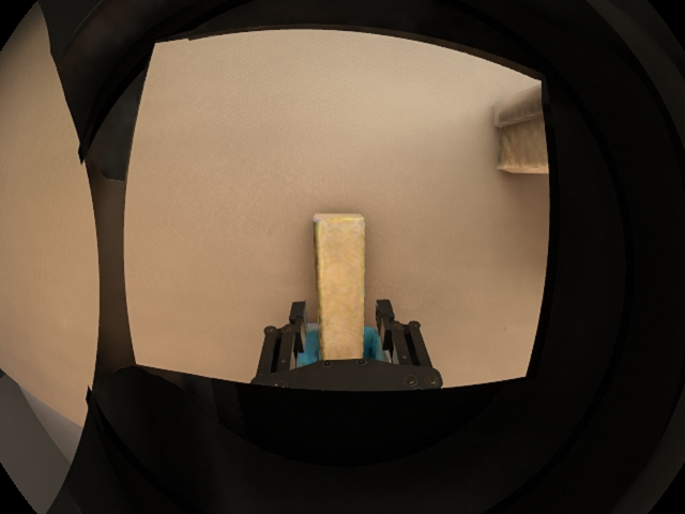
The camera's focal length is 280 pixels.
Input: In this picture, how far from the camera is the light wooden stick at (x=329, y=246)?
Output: The light wooden stick at (x=329, y=246) appears at a camera distance of 17.7 cm.
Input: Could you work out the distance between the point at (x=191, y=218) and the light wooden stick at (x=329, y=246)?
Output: The distance from the point at (x=191, y=218) to the light wooden stick at (x=329, y=246) is 12.0 cm.
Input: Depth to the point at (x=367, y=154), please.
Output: The point at (x=367, y=154) has a depth from the camera of 19.2 cm.
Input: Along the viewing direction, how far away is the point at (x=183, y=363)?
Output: The point at (x=183, y=363) lies at roughly 23.7 cm from the camera.
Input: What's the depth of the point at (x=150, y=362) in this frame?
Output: From the viewpoint of this photo, the point at (x=150, y=362) is 23.8 cm away.
